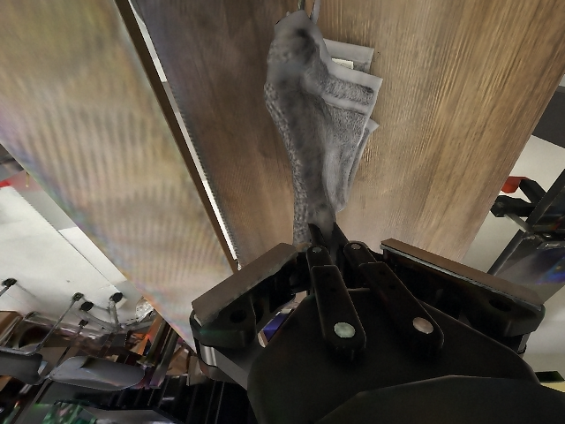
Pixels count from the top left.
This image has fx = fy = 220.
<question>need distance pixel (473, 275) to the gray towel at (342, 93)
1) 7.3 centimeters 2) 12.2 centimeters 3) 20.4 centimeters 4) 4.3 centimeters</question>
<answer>3</answer>
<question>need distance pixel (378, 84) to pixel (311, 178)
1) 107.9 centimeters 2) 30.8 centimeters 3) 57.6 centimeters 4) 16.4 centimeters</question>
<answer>4</answer>
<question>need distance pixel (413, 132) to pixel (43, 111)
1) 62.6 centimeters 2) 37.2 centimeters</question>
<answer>2</answer>
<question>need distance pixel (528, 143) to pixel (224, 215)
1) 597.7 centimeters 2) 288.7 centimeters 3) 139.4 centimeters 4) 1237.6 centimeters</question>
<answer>3</answer>
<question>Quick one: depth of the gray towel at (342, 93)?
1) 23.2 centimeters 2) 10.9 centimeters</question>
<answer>1</answer>
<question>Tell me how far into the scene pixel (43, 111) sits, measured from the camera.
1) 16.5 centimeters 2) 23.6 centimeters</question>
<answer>1</answer>
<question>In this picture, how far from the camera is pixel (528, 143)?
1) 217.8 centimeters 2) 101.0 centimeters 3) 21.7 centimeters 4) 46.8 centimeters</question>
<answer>2</answer>
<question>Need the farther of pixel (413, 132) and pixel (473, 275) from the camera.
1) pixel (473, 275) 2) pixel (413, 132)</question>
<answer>2</answer>
